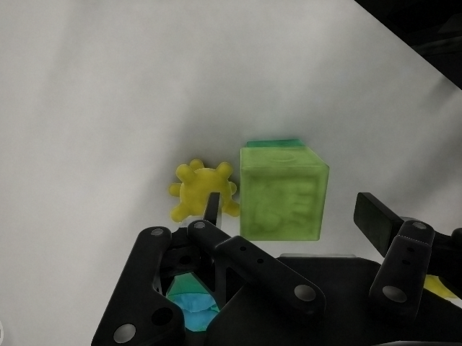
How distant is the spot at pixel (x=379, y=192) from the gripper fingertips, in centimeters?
16.0 cm

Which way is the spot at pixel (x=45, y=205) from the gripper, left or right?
left

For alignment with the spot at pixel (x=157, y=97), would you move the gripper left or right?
left

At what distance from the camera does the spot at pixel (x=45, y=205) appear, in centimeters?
28.7 cm

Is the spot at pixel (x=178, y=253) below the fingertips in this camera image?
yes

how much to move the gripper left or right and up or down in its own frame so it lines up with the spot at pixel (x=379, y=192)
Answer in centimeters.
12.3 cm to the right; 4.0 cm down

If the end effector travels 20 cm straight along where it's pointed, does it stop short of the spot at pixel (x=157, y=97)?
no

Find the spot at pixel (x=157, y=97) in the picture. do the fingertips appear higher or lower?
lower

